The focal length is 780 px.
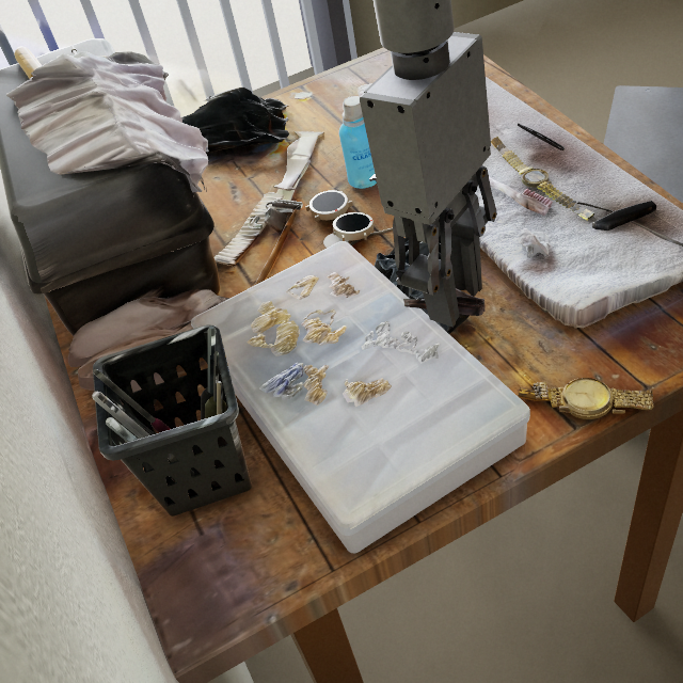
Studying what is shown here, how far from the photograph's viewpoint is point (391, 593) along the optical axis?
4.341 feet

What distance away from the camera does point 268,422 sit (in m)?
0.656

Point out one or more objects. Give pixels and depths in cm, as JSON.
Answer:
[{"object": "gold jewelry", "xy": [265, 322], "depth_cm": 73.5}, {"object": "clear organiser box", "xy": [473, 427], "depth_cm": 62.0}]

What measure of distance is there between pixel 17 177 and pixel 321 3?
1.842 metres

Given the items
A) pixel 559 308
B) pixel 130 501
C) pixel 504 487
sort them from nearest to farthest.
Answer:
pixel 504 487
pixel 130 501
pixel 559 308

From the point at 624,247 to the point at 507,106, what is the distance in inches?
12.02

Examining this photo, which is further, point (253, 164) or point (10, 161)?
point (253, 164)

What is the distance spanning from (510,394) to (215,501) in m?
0.262

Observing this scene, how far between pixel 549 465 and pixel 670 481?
1.273 ft

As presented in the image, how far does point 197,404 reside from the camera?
27.14 inches

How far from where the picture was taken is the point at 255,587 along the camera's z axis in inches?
23.70

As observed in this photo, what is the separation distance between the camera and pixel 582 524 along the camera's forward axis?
1356mm

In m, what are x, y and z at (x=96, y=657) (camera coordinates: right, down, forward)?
(-0.123, 0.159, 0.393)

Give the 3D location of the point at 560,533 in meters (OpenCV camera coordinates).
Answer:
(0.379, 0.331, 1.352)

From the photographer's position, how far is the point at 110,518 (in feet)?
2.095

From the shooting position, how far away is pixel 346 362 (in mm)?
689

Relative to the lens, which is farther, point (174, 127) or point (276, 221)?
point (276, 221)

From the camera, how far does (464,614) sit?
1.279m
